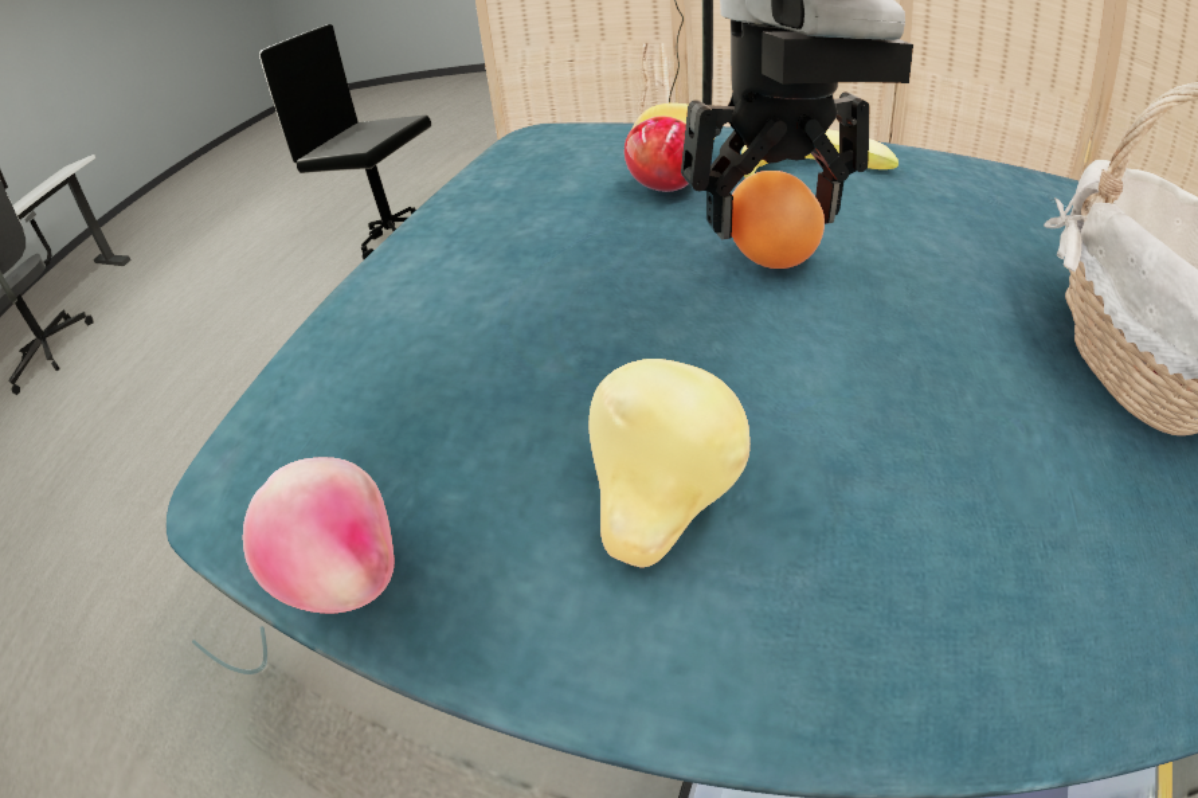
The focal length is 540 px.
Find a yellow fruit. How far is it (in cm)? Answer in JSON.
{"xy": [650, 456], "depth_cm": 22.2}
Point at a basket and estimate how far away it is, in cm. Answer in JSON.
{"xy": [1193, 257], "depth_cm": 27.2}
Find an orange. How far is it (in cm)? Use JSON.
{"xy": [762, 214], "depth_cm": 37.2}
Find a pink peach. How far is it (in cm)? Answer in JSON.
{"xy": [304, 521], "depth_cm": 19.5}
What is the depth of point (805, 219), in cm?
36.8
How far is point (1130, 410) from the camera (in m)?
0.26
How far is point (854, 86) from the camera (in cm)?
104.7
